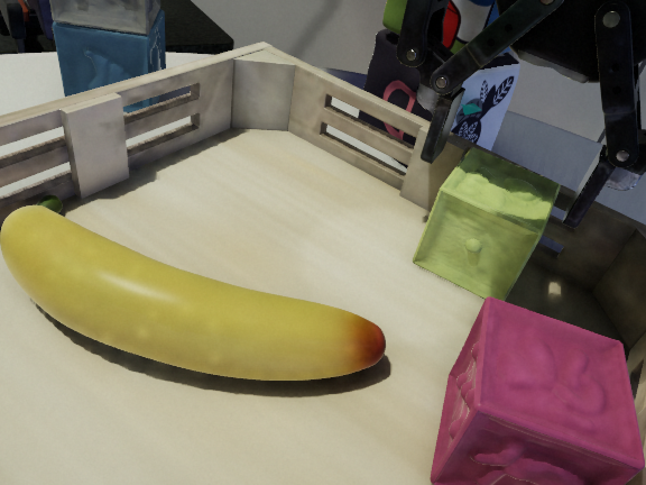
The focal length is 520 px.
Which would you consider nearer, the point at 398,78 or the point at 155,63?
the point at 398,78

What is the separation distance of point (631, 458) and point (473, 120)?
0.808 ft

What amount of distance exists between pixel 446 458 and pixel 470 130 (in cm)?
23.9

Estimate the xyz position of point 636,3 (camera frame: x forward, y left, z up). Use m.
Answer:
(0.186, -0.117, 0.089)

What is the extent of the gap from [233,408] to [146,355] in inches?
1.53

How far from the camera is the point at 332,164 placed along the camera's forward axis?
35.0cm

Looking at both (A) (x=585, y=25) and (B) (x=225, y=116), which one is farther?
(B) (x=225, y=116)

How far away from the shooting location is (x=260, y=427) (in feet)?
0.66

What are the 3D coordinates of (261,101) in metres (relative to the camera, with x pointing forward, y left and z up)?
(0.355, 0.041, 0.095)

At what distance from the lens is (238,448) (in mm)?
193

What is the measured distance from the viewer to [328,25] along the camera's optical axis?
1.25m

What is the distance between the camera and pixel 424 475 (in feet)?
0.64

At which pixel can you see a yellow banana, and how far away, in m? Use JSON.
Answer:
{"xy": [56, 261], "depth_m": 0.199}

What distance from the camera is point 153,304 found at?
0.19 m

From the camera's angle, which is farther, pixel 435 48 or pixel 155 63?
pixel 155 63

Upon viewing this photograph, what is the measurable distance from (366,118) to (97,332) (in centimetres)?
25.0

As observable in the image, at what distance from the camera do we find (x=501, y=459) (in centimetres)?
17.1

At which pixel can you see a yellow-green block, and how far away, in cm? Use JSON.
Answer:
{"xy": [509, 212], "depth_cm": 24.9}

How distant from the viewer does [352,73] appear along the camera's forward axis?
1.571 feet
